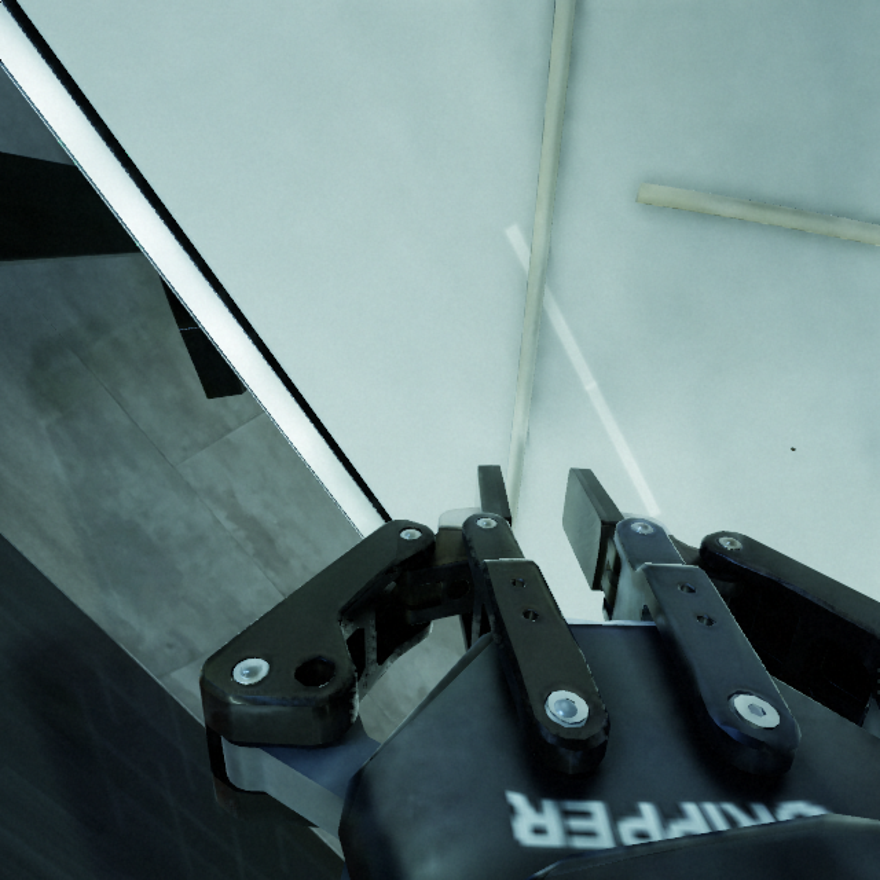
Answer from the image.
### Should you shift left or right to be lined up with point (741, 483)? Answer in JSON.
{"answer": "right"}

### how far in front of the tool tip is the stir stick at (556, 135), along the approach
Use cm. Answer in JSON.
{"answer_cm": 5}

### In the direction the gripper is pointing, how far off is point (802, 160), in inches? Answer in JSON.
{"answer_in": 2}

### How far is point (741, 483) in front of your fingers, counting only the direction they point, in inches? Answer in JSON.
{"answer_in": 2}

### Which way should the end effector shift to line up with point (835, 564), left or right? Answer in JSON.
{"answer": "right"}

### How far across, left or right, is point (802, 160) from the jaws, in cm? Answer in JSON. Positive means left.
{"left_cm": -10}

